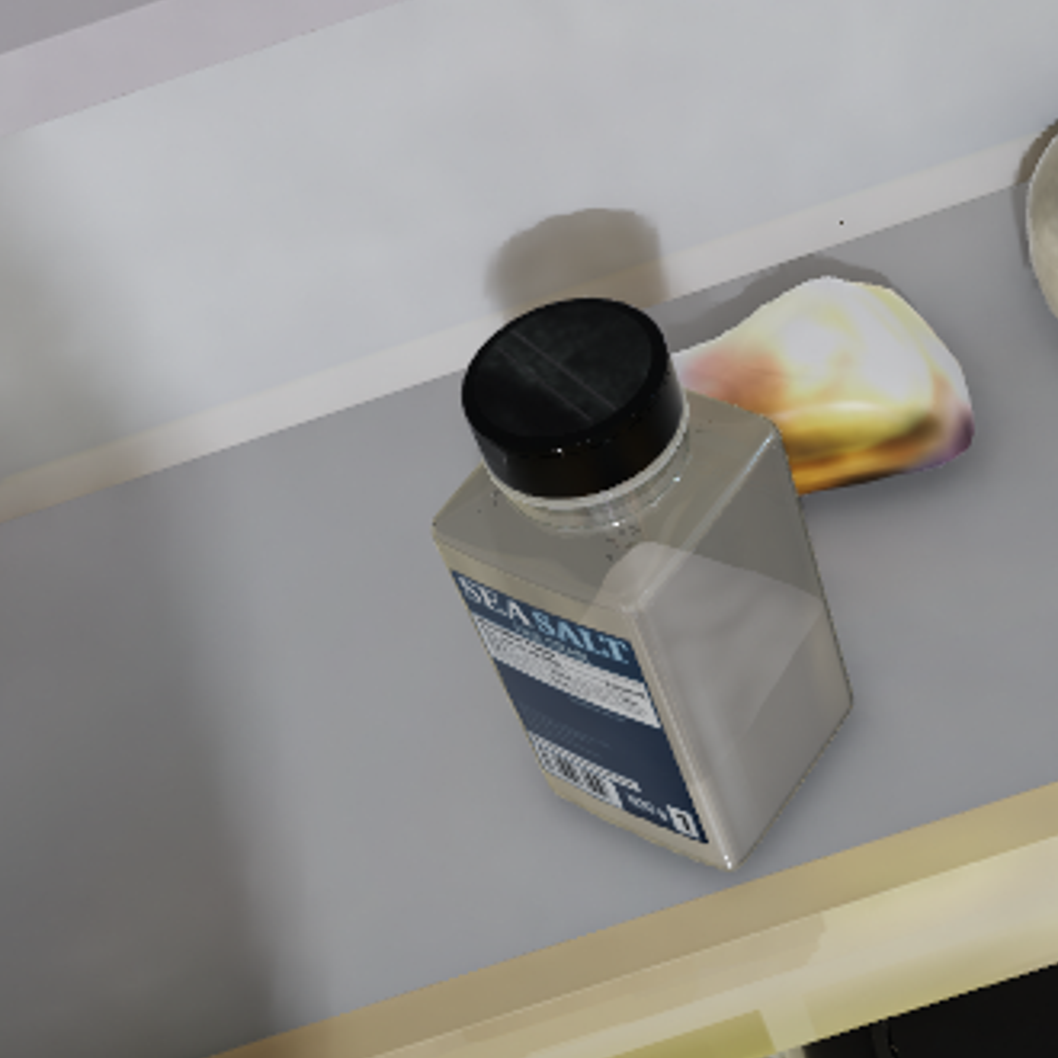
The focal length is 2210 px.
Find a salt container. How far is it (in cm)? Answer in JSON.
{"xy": [639, 706], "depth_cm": 59.4}
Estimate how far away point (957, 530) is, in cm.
71.7
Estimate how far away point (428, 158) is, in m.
0.755
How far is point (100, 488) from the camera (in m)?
0.829
